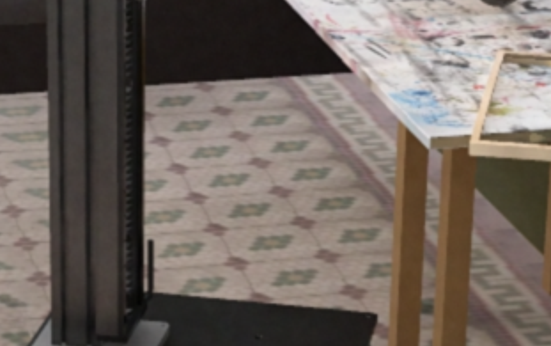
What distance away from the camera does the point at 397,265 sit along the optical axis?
415.5 centimetres

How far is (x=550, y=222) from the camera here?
15.457 ft

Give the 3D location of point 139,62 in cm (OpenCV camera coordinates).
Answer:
(-20.6, -16.6, 340.8)

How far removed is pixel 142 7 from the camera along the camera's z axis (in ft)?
11.08

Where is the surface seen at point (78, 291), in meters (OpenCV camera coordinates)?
(-0.302, 0.182, 3.452)

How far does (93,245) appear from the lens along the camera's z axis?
342.2 cm

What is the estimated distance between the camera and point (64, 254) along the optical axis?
344.9cm

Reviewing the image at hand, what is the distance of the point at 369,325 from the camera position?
3628 mm

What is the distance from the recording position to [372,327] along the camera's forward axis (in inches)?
142.59

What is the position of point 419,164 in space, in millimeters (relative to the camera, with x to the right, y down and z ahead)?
(259, -16, 4083)

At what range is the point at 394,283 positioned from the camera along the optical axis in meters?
4.18

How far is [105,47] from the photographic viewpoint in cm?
327.7
